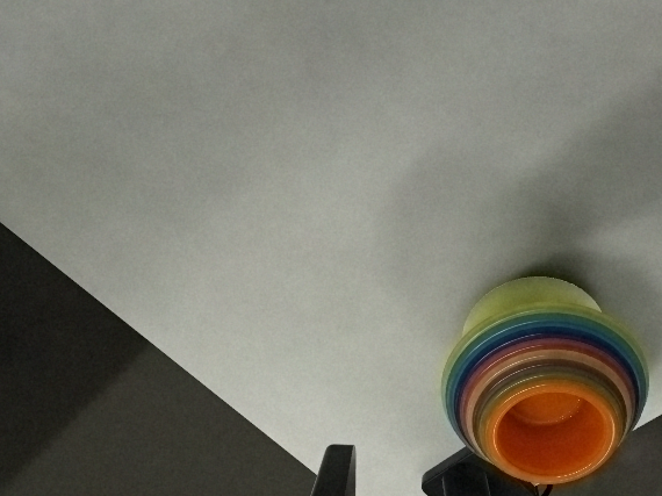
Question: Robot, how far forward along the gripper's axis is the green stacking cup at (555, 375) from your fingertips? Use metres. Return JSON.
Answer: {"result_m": 0.057}

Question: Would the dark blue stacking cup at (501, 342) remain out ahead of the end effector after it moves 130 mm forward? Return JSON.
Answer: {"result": false}

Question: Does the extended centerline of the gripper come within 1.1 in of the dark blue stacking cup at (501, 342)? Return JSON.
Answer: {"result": true}

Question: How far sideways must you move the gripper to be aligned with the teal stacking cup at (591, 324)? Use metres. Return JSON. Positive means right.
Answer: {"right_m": 0.041}

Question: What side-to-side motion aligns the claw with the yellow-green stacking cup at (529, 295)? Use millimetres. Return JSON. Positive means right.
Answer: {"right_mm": 23}

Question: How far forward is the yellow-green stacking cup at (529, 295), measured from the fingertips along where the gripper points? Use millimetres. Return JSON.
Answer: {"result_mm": 102}

